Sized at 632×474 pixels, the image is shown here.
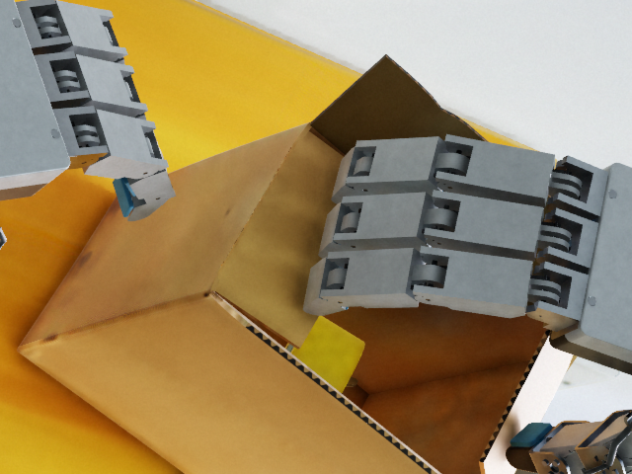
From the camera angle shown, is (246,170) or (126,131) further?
(246,170)

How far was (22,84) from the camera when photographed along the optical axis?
1495mm

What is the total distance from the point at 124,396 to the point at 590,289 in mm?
341

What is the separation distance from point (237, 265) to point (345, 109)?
0.11 meters

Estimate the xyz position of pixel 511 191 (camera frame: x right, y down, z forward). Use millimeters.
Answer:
(105, -25, 1591)

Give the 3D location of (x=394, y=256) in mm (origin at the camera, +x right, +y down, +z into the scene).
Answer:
(42, 10, 1595)

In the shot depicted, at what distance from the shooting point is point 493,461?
5.507 ft

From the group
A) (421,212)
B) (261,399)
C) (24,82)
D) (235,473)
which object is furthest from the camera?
(235,473)

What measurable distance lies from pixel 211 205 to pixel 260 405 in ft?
0.39

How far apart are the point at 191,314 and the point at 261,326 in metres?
0.25

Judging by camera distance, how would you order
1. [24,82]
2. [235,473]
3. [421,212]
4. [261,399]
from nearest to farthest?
[24,82] → [421,212] → [261,399] → [235,473]

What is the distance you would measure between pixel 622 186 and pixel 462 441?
0.26m

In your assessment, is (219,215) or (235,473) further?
(235,473)

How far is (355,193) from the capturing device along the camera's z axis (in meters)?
1.65

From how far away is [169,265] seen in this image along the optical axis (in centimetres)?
169.3

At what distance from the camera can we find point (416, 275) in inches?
62.43

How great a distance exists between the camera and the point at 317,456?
1.74 meters

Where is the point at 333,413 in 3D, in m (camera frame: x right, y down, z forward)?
(0.010, 0.100, 1.679)

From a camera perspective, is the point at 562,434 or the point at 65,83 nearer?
the point at 65,83

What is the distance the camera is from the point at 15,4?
4.963 ft

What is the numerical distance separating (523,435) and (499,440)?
0.065 feet

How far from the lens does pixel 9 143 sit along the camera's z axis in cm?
147.6

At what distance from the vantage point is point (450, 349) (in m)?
1.83
